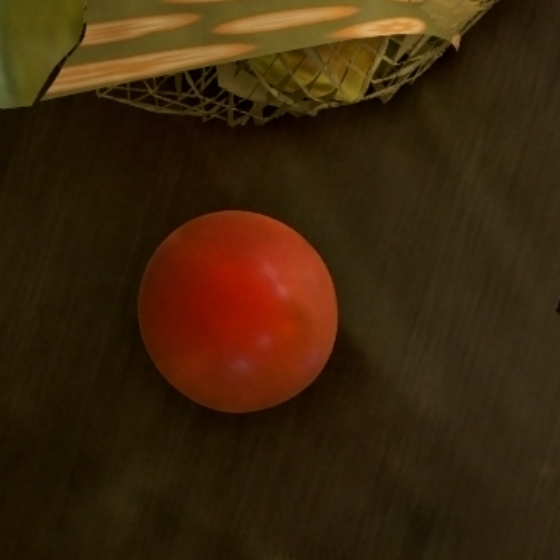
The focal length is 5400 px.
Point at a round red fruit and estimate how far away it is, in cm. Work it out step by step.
Position in the image: (269, 302)
Edges: (237, 210), (237, 413)
Span in pixels = 413 − 210 = 203 px
Actual span ≈ 6.0 cm
Depth = focal length × actual span / span in pixels = 5400 × 6.0 / 203 = 159.6 cm
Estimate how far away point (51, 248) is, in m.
1.650
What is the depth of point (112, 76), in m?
1.600
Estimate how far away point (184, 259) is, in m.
1.595
